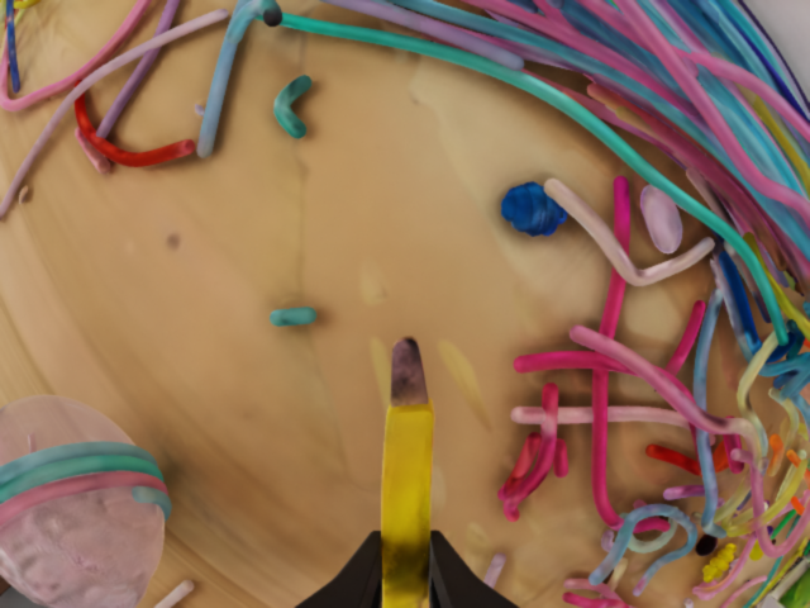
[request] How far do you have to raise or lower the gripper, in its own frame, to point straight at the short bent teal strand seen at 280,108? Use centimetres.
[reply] 14.5 up
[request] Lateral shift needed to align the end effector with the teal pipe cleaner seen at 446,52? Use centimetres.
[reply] 1.5 to the right
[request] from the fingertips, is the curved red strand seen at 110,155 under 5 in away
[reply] no
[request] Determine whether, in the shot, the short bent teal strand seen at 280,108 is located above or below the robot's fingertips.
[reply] above
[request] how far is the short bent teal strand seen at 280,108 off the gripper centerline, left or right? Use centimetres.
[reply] 4.8 to the left
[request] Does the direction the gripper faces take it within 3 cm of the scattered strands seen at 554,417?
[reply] no
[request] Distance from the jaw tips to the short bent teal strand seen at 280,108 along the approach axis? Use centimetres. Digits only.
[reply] 4.2
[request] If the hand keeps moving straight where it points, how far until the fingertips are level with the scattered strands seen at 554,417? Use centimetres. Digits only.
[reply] 3.6
